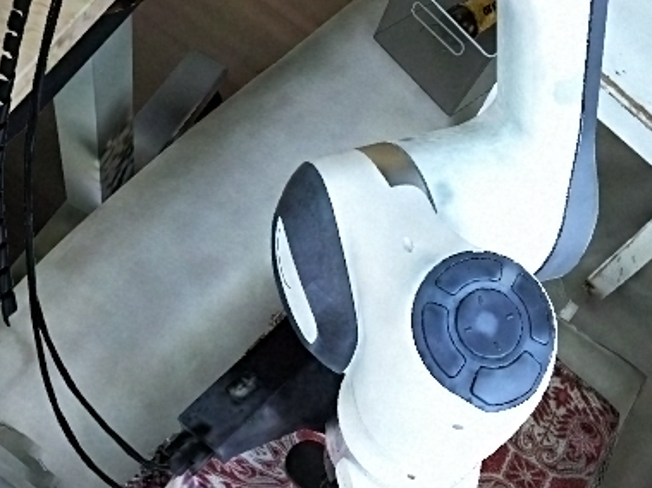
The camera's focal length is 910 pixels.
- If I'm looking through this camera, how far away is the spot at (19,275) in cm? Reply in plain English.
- The range from the camera to the spot at (19,275) is 128.1 cm.
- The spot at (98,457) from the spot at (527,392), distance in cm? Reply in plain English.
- A straight line from the spot at (98,457) to the spot at (527,392) would be 60.5 cm long.
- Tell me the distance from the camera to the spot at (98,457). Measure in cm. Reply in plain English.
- The spot at (98,457) lies at roughly 90.0 cm from the camera.
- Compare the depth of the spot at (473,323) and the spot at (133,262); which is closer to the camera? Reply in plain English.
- For the spot at (473,323) versus the spot at (133,262), closer to the camera is the spot at (473,323).
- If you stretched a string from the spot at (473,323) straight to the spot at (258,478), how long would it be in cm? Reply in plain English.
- The distance separating the spot at (473,323) and the spot at (258,478) is roughly 44.5 cm.
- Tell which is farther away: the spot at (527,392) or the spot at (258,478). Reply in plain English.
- Comparing how far the spot at (527,392) and the spot at (258,478) are from the camera, the farther is the spot at (258,478).
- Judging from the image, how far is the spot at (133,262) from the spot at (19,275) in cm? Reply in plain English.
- Between the spot at (133,262) and the spot at (19,275), the distance is 39.7 cm.
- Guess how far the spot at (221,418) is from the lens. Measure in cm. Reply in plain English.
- The z-distance from the camera to the spot at (221,418) is 53.7 cm.
